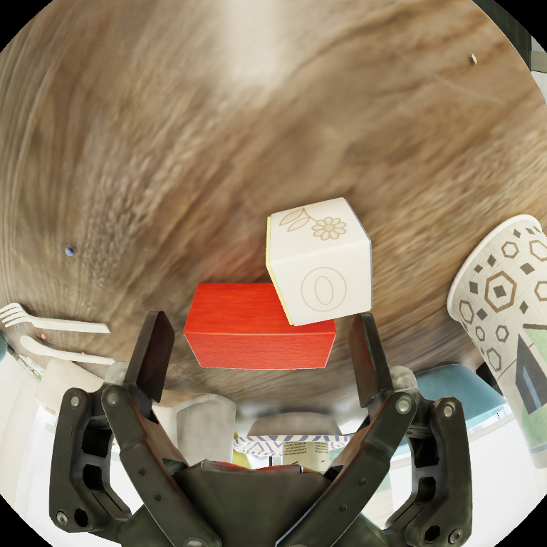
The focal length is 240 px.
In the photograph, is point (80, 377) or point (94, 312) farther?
point (80, 377)

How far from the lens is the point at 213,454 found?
16.0cm

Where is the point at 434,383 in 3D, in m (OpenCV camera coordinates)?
(0.139, 0.095, 0.161)

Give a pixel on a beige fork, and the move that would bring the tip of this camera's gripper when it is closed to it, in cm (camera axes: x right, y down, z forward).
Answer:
(57, 326), offset (-16.2, 2.7, 1.7)

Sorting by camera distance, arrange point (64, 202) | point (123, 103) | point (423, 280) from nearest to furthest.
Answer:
point (123, 103), point (64, 202), point (423, 280)

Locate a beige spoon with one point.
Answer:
[28, 341]

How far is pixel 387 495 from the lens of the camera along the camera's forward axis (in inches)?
10.03

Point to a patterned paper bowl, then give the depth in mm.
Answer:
(260,432), 221 mm

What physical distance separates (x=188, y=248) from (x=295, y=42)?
0.088 m

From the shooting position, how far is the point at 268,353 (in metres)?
0.097

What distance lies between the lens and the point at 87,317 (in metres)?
0.134

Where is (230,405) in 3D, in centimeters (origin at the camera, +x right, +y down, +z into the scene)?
(-4.2, 12.8, 20.8)

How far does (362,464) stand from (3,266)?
0.247 m

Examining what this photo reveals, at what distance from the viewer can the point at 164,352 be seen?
0.098 m

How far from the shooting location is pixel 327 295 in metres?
0.073

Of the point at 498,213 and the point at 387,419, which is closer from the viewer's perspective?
the point at 387,419

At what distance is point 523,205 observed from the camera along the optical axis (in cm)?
7.6

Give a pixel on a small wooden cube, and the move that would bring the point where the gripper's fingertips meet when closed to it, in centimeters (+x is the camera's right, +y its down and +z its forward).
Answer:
[298,255], offset (1.3, -1.9, -5.2)

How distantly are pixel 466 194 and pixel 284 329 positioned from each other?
98 mm

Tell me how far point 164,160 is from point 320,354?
98 mm

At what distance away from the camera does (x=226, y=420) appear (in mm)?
193
